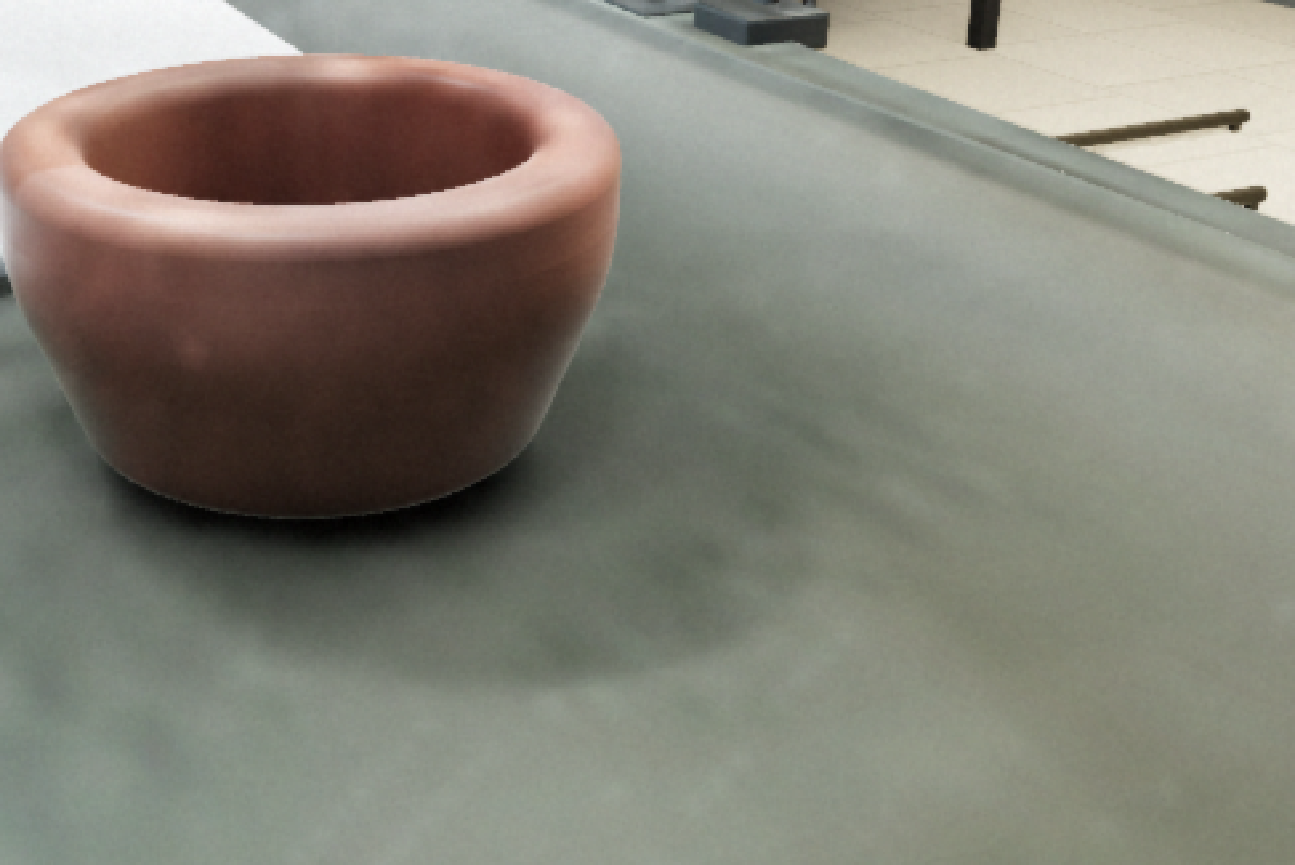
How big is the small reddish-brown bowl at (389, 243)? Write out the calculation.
Actual size: about 6.1 cm
Edges: (11, 286), (602, 286)
Size in pixels = 602 - 11 = 591 px
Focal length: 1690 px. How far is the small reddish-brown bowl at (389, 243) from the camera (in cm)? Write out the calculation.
Depth = focal length * actual size / size in pixels = 1690 * 6.1 / 591 = 17.4 cm
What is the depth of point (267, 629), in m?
0.16
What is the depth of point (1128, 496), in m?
0.19
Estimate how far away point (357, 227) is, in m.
0.16
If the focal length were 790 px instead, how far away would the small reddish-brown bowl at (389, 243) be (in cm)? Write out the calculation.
Depth = focal length * actual size / size in pixels = 790 * 6.1 / 591 = 8.2 cm
